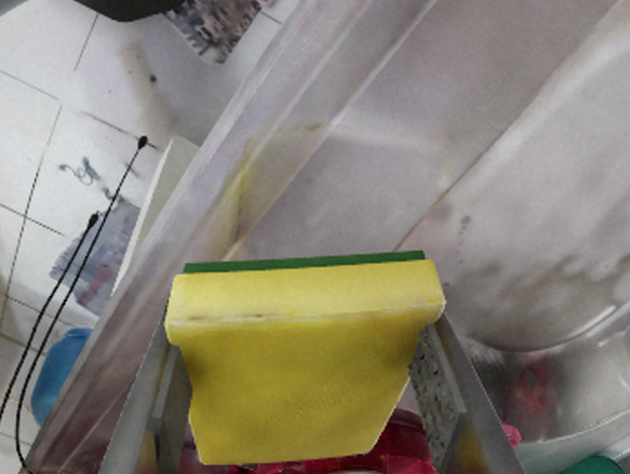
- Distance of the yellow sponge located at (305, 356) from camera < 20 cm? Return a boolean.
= true
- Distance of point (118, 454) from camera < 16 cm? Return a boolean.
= true
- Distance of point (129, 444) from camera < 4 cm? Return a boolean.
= false
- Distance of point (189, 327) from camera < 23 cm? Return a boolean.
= true
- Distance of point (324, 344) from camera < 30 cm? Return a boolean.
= true
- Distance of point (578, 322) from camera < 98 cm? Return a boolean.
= true
